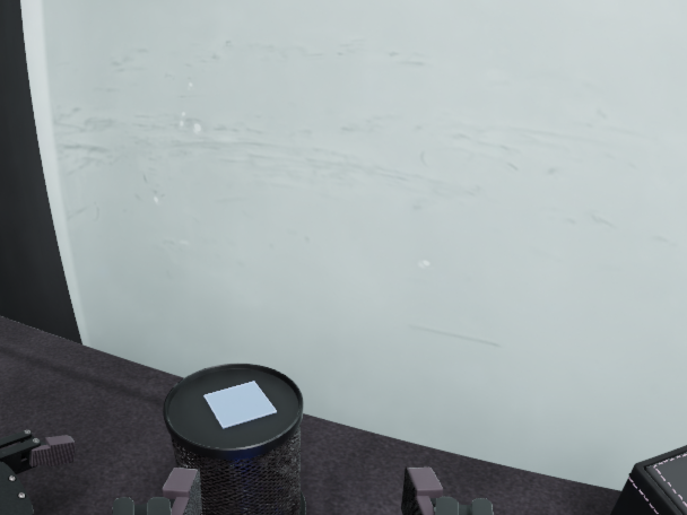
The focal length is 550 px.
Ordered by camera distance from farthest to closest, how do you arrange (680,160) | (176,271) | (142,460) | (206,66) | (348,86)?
1. (176,271)
2. (206,66)
3. (348,86)
4. (680,160)
5. (142,460)

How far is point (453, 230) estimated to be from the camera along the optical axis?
627mm

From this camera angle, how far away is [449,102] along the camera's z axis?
57.6 centimetres

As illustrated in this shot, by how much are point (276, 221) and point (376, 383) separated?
0.262 m

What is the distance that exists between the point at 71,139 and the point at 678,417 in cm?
98.1

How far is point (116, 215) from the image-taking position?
2.704 ft

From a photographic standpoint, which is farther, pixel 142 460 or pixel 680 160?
pixel 680 160

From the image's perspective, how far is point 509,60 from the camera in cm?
53.5

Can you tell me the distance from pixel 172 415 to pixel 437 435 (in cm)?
52.0

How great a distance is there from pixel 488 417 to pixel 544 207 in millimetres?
295

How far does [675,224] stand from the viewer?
0.521 metres

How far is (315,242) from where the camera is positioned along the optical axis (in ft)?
2.309

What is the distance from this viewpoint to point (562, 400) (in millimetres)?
645

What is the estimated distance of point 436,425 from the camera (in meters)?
0.733

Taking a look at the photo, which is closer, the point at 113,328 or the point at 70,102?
the point at 70,102

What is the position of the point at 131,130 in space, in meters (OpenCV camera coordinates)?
(-0.309, -0.193, 0.752)

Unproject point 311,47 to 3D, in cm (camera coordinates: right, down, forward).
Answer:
(-3.5, -24.7, 61.1)

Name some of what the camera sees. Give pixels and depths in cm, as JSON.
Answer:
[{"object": "black mesh pen holder", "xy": [238, 394], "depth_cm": 32.4}]
